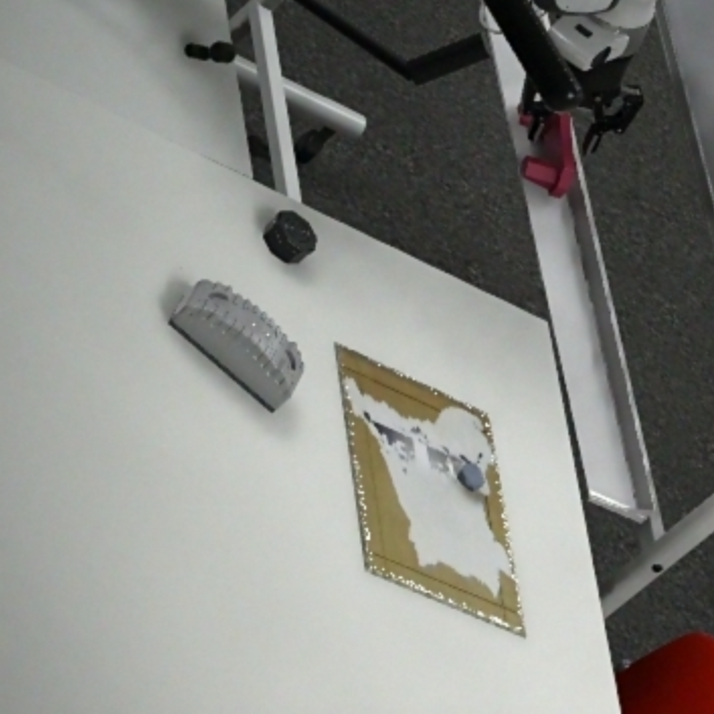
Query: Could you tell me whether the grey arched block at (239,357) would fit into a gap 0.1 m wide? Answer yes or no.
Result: Yes.
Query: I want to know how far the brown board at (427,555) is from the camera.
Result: Approximately 3.77 m.
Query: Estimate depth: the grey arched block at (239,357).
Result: Approximately 3.70 m.
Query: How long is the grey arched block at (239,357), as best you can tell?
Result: Approximately 0.14 m.
